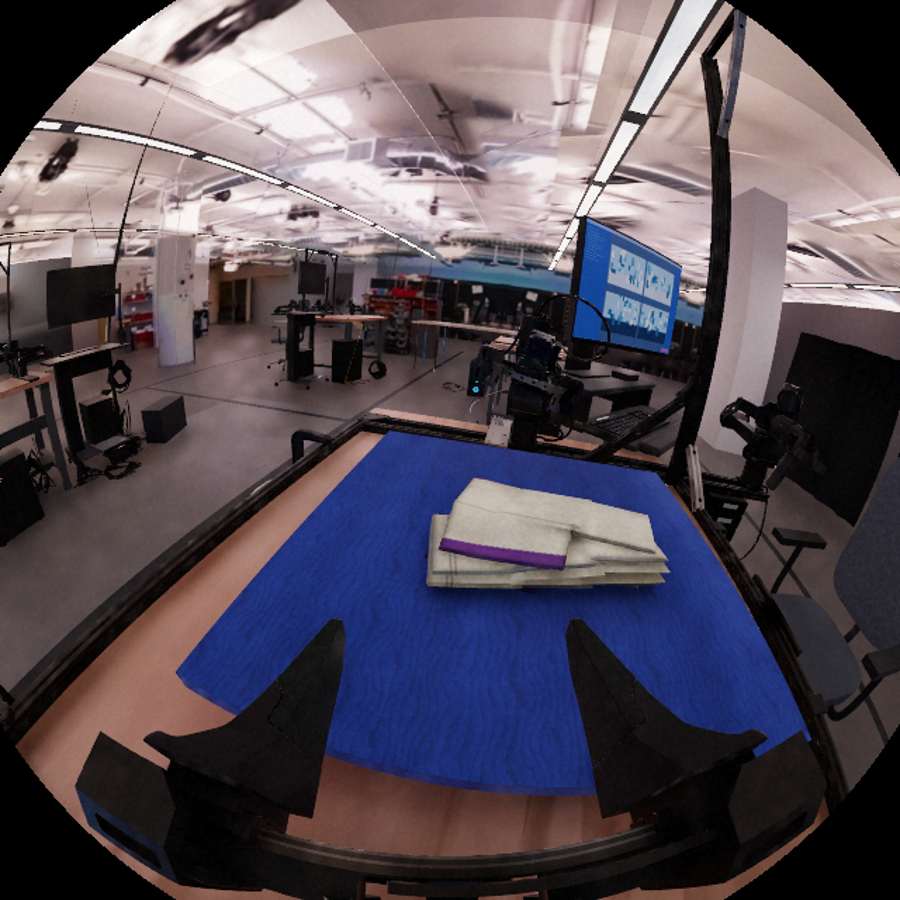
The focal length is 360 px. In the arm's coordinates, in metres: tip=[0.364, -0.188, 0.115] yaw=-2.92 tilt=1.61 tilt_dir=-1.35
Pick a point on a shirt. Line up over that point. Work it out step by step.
Shirt: pixel (626, 550)
Going straight down, the gripper lands at: (432, 740)
Error right in the picture ≈ 0.165 m
Error up in the picture ≈ 0.148 m
Picture right, in the arm's axes = (cos(yaw), sin(yaw)) = (cos(-2.92), sin(-2.92)) = (-0.976, -0.220)
Picture up, in the arm's axes = (-sin(yaw), cos(yaw)) = (0.220, -0.976)
Move = error right × picture right + error up × picture up = 0.165 × (-0.976, -0.220) + 0.148 × (0.220, -0.976) = (-0.128, -0.181) m
Target = tip + move = (0.364, -0.188) + (-0.128, -0.181) = (0.236, -0.369) m
Length of the move = √((-0.128)² + (-0.181)²) = 0.222 m
Lined up before moving (within 0.02 m)? 0.222 ≥ 0.02, so no
